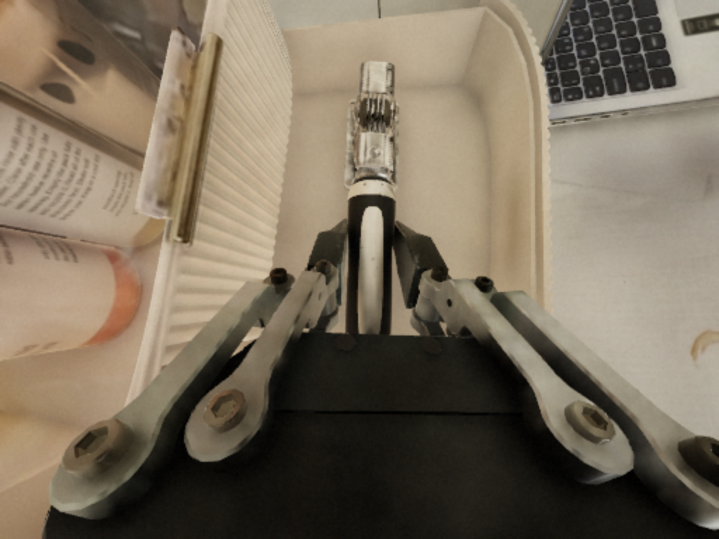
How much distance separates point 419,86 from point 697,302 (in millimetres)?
301

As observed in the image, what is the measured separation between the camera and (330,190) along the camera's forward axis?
16.9cm

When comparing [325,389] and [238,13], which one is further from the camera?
[238,13]

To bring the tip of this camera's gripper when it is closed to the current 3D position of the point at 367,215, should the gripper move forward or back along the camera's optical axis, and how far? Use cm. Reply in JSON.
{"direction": "back", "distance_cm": 1.9}

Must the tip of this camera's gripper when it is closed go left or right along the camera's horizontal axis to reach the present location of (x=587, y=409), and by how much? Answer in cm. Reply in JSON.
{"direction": "right", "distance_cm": 2.7}

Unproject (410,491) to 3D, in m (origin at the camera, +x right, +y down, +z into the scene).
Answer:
(0.007, 0.030, 0.030)

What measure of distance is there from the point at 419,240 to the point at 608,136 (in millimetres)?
279

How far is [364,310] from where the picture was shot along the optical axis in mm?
106

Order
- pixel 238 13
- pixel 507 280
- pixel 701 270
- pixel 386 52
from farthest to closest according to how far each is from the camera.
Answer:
pixel 701 270, pixel 386 52, pixel 507 280, pixel 238 13

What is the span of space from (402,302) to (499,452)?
117mm

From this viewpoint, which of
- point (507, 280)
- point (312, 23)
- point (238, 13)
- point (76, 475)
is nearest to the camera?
point (76, 475)

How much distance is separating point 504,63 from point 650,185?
0.693 ft

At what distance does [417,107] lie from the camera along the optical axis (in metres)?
0.167

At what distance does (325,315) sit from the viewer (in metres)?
0.077

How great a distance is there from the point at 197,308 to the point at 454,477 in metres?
0.083

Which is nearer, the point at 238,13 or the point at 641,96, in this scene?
the point at 238,13

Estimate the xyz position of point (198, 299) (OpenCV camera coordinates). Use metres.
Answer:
(-0.054, 0.010, 0.075)

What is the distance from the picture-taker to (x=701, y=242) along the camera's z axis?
0.645 feet

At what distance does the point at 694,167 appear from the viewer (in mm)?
205

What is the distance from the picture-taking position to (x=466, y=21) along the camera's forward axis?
5.06 inches

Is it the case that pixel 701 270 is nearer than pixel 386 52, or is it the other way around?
pixel 386 52

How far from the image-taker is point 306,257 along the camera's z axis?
0.541 feet

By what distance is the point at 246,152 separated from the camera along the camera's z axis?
93 mm

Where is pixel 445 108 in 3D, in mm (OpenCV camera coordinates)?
(64, -120, 164)

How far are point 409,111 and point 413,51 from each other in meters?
0.033

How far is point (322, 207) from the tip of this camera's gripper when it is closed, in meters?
0.053

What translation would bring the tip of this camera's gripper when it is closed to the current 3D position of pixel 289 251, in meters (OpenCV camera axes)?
(-0.060, 0.014, 0.033)
